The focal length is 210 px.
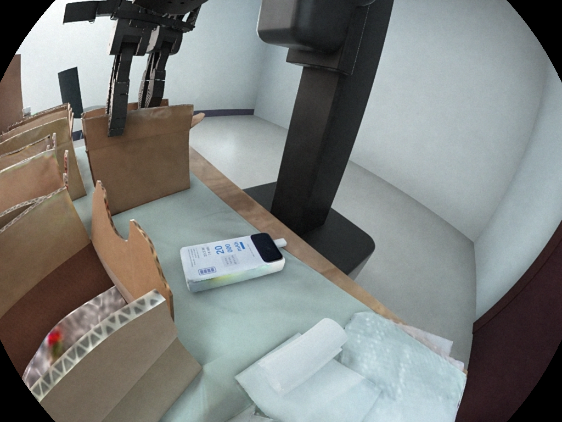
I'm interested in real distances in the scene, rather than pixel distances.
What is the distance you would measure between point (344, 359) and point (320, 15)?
56.2 centimetres

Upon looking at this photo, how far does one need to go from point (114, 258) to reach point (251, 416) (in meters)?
0.184

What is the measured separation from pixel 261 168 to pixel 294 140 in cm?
132.3

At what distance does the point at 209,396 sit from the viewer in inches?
6.11

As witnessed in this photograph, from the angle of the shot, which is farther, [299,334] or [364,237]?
[364,237]

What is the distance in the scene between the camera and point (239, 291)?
0.918 ft

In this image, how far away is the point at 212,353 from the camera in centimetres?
19.8

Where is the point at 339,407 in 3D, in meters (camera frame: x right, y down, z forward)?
(0.064, 0.217, 0.157)

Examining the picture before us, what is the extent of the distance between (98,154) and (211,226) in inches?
9.80

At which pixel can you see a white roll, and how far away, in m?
(317, 350), 0.189 m

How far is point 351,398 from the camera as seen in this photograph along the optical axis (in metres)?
0.167

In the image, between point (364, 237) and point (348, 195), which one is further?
point (348, 195)

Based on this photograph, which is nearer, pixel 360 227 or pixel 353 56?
pixel 353 56

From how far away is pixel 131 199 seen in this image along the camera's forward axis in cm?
35.1

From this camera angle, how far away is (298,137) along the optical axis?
0.599 metres

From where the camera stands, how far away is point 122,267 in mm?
105

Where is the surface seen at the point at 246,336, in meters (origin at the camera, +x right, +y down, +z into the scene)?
(-0.043, 0.153, 0.227)

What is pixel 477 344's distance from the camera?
2.097ft
